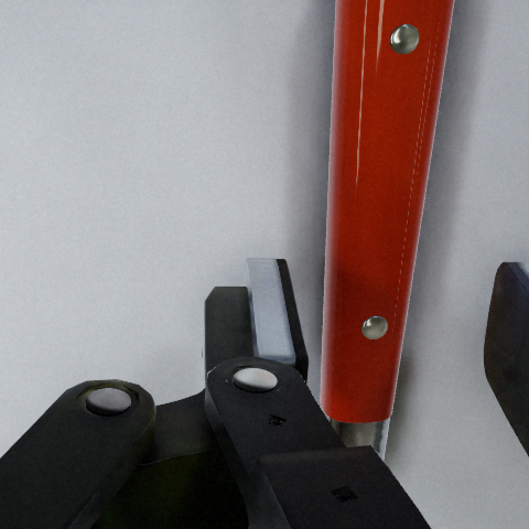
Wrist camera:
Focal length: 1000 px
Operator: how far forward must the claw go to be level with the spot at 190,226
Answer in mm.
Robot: 18 mm
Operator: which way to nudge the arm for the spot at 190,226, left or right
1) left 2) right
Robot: 1)
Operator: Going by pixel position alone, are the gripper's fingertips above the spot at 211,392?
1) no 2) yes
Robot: 2)
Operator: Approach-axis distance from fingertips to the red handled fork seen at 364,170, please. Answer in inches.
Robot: 0.2 in
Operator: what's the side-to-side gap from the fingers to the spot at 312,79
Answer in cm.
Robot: left 1.2 cm
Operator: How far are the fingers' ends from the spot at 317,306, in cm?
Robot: 2.1 cm
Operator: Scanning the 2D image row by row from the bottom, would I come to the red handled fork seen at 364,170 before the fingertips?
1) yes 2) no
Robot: 2)
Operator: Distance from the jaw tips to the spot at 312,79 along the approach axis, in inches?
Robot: 0.8 in
